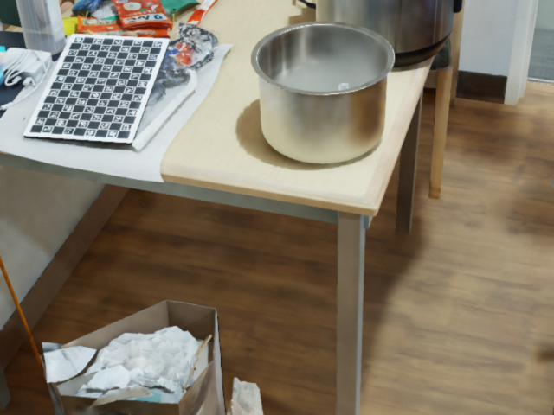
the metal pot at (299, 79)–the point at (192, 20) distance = 1.3ft
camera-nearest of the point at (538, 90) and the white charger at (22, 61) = the white charger at (22, 61)
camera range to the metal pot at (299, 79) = 6.0ft
